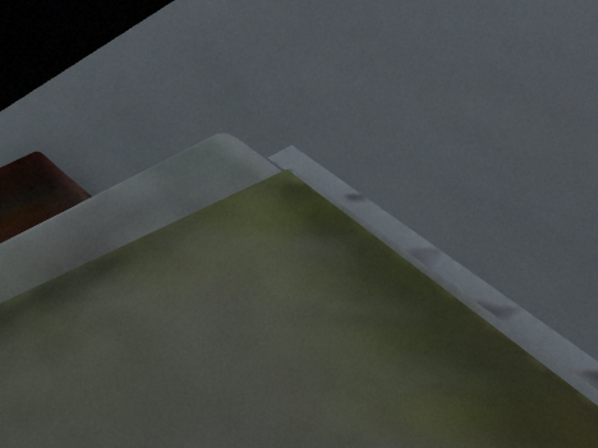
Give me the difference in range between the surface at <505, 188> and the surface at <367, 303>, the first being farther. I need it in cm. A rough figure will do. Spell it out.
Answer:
twenty-five centimetres
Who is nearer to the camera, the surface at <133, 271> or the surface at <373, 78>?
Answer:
the surface at <133, 271>
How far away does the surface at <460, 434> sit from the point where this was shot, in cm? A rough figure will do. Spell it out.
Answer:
twenty-one centimetres
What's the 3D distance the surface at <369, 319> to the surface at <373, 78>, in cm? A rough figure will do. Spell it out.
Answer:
thirty centimetres
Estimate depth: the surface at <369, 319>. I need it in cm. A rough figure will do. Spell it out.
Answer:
twenty-two centimetres
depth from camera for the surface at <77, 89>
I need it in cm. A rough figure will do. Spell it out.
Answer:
fifty-one centimetres
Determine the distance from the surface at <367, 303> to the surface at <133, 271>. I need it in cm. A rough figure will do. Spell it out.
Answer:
three centimetres
